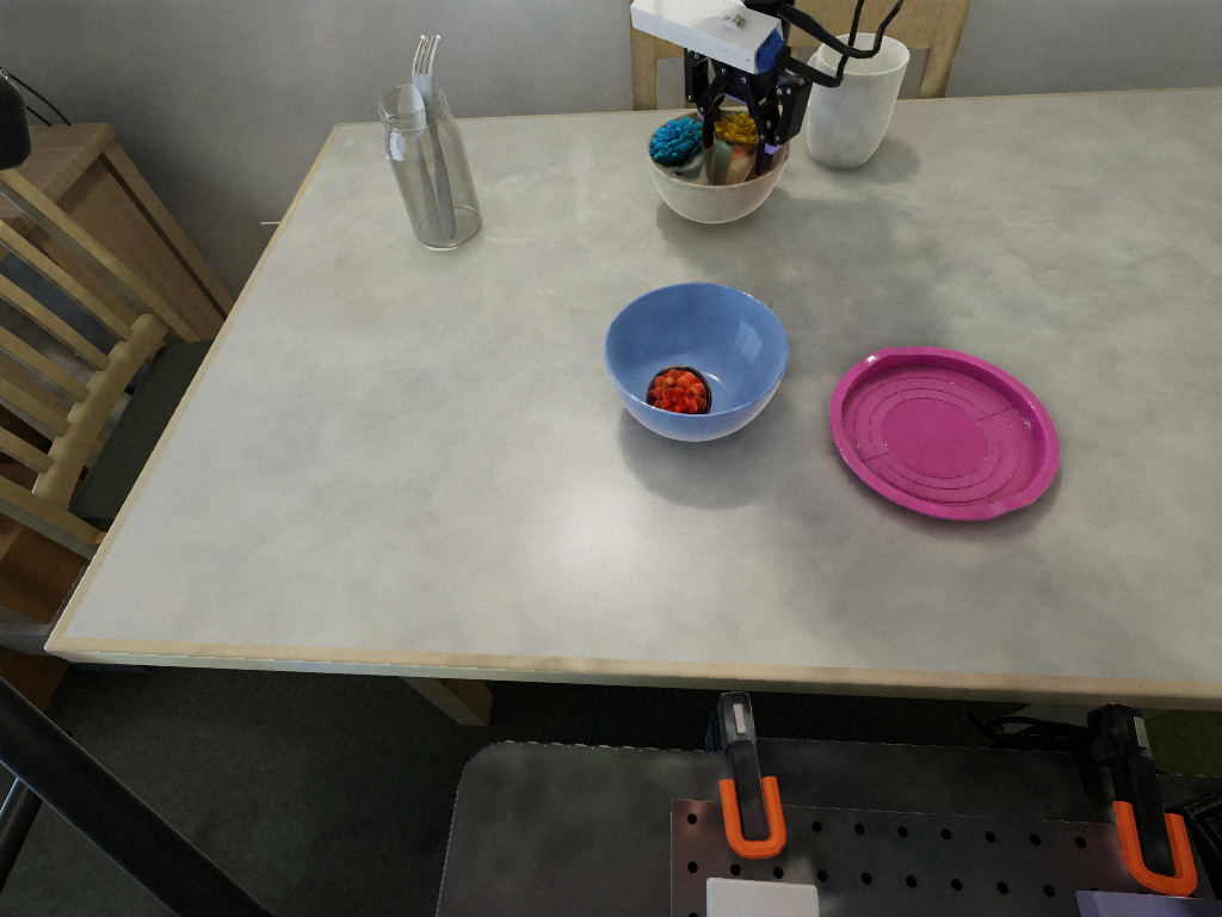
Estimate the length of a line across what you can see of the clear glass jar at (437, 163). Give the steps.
Real span ≈ 7.9 cm
Edge pixels: (393, 175), (467, 156)
Span in pixels = sqrt((467 - 393)^2 + (175 - 156)^2) = 76 px
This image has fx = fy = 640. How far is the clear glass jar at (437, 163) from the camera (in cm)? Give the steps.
Distance from the camera = focal length * real span / span in pixels = 640 * 7.9 / 76 = 66.5 cm
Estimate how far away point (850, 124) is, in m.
0.706
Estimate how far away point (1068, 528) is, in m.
0.483
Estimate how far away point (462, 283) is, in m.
0.694
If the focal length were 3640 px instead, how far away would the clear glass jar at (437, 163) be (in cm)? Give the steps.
Distance from the camera = focal length * real span / span in pixels = 3640 * 7.9 / 76 = 378.4 cm
